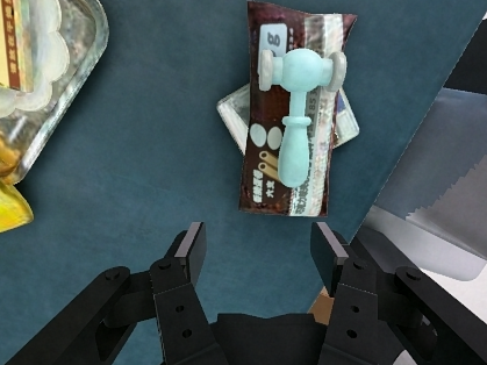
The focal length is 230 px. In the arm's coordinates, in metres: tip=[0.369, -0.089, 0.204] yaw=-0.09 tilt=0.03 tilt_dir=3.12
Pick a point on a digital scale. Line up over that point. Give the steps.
Digital scale: at (235, 109)
Going straight down, the gripper lands at: (257, 181)
Error right in the image ≈ -0.024 m
Error up in the image ≈ 0.073 m
Image right, in the arm's axes = (cos(yaw), sin(yaw)) = (cos(-0.09), sin(-0.09)) = (0.996, -0.090)
Image up, in the arm's axes = (-sin(yaw), cos(yaw)) = (0.090, 0.996)
Move = error right × image right + error up × image up = -0.024 × (0.996, -0.090) + 0.073 × (0.090, 0.996) = (-0.017, 0.075) m
New position = tip + move = (0.369, -0.089) + (-0.017, 0.075) = (0.352, -0.014) m
Length of the move = √((-0.017)² + 0.075²) = 0.077 m
Already lined up (within 0.02 m)? 0.077 ≥ 0.02, so no
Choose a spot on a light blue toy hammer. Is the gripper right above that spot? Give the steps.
Light blue toy hammer: at (301, 79)
Going straight down, the gripper lands at: (257, 181)
Error right in the image ≈ 0.035 m
Error up in the image ≈ 0.098 m
Image right, in the arm's axes = (cos(yaw), sin(yaw)) = (cos(-0.09), sin(-0.09)) = (0.996, -0.090)
Image up, in the arm's axes = (-sin(yaw), cos(yaw)) = (0.090, 0.996)
Move = error right × image right + error up × image up = 0.035 × (0.996, -0.090) + 0.098 × (0.090, 0.996) = (0.044, 0.094) m
New position = tip + move = (0.369, -0.089) + (0.044, 0.094) = (0.413, 0.005) m
Length of the move = √(0.044² + 0.094²) = 0.104 m
Lined up (within 0.02 m)? 0.104 ≥ 0.02, so no
